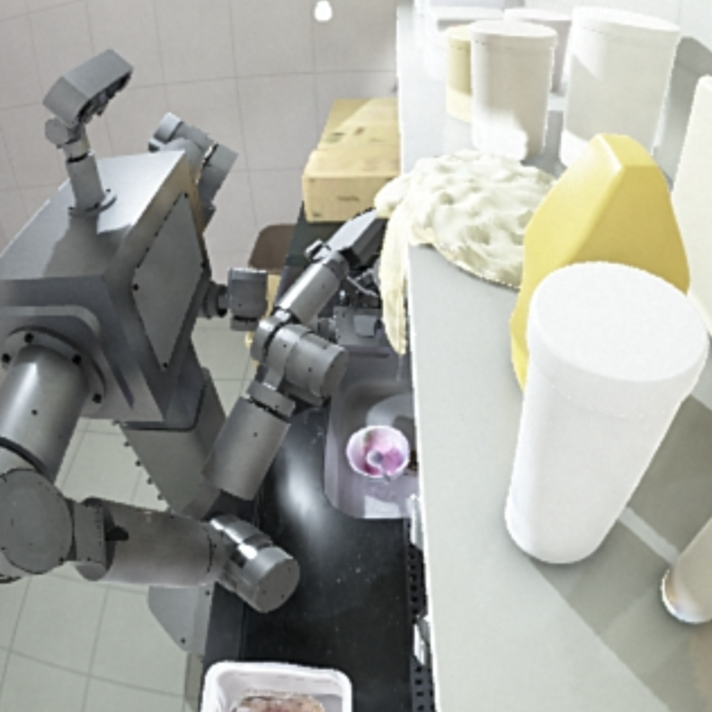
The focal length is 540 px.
[INFO] distant one of the cream dish towel at pixel column 499, row 201, the white jar at pixel column 618, row 375: cream dish towel
[INFO] the white tin at pixel column 623, row 91 observed depth (centimetres): 41
[INFO] lens-to-spot at column 688, row 465 distance (centimetres): 25
[INFO] the spot at column 176, row 217 distance to camera (centimetres): 69
